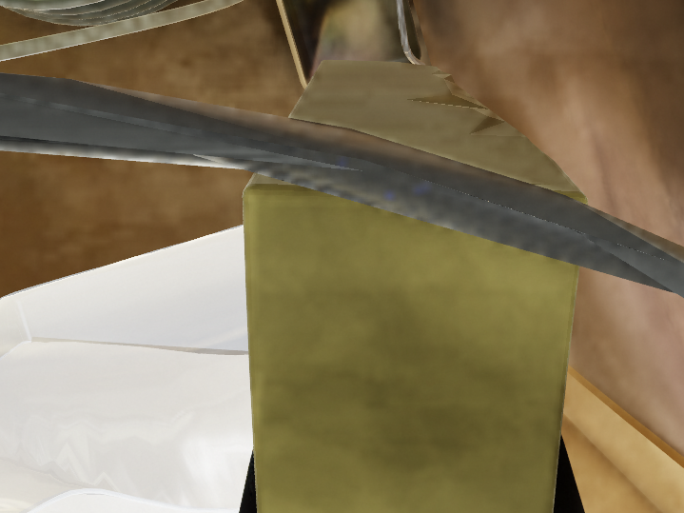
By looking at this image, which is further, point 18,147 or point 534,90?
point 534,90

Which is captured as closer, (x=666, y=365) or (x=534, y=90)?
(x=666, y=365)

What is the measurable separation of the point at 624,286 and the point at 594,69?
6.4cm

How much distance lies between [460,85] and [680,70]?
165mm

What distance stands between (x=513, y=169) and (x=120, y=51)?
28.6 centimetres

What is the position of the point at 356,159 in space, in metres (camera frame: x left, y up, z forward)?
(-0.001, 0.006, 0.047)

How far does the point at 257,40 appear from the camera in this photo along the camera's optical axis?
352 millimetres

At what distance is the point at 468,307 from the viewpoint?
0.307ft

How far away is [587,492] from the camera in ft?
0.87

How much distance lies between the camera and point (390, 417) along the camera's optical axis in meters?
0.10

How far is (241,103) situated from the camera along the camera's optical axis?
35.7cm

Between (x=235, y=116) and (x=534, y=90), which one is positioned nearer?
(x=235, y=116)

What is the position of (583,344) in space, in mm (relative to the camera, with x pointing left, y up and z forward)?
(-86, -31, 277)

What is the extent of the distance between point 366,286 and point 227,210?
28.0 centimetres

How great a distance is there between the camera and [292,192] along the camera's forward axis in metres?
0.09

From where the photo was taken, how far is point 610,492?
0.860 ft

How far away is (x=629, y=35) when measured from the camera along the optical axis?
0.18 meters

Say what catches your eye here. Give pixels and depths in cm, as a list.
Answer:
- coil (122,6): 31.1 cm
